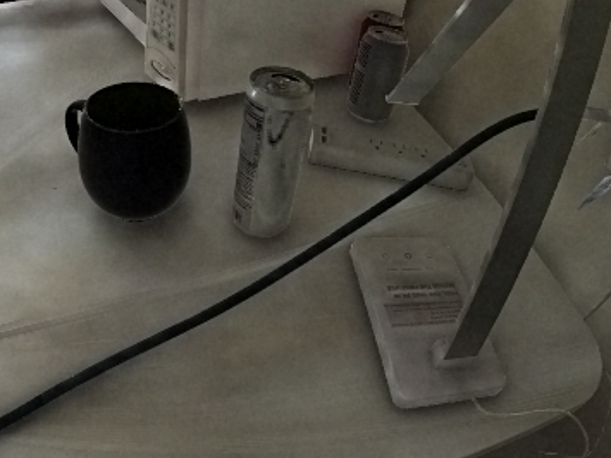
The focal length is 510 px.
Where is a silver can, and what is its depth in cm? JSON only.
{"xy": [281, 93], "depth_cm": 39.3}
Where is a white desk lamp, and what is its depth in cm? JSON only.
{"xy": [441, 309], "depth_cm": 41.2}
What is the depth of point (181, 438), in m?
0.322
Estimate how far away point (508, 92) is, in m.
0.558
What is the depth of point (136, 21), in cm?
77.6
